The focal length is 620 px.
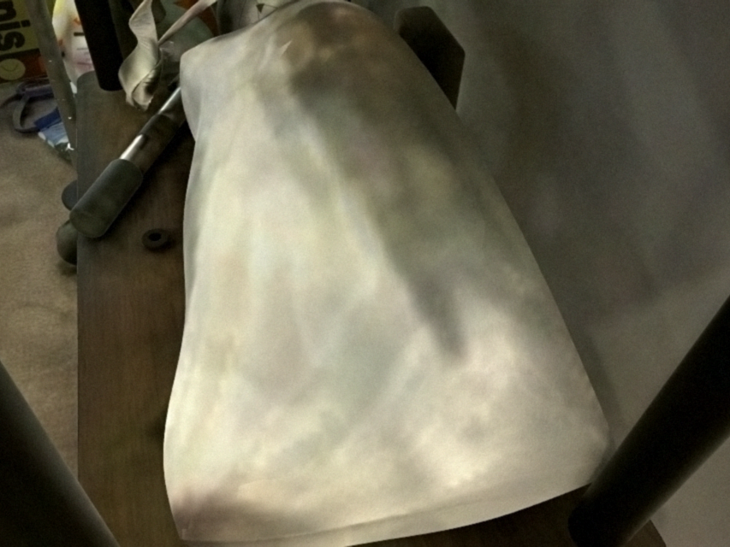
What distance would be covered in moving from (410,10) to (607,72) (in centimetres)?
16.2

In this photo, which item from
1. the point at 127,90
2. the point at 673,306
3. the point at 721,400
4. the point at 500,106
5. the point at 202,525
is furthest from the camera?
the point at 500,106

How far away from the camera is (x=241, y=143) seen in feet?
1.300

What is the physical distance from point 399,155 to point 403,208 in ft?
0.109

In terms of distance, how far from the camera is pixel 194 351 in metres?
0.320

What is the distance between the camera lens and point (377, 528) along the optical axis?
0.285 m

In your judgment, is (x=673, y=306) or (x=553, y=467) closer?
(x=553, y=467)

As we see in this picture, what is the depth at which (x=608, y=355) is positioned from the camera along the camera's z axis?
1.611 feet

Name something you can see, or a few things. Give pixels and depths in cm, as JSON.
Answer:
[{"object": "white bag", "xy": [375, 228], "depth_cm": 30.4}, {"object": "dark grey cylindrical handle", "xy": [106, 191], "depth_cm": 47.2}]

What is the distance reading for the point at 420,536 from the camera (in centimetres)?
33.1

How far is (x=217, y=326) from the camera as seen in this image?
0.321 m

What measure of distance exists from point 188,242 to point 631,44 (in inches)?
12.47

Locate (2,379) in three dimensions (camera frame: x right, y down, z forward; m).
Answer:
(-0.066, 0.019, 0.113)

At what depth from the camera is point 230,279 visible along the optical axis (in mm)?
335

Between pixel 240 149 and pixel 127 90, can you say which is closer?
pixel 240 149

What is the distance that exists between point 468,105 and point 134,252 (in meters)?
0.369

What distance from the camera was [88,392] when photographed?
1.253 ft

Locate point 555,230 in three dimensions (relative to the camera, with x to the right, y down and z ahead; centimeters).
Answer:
(16.3, -3.7, 53.3)
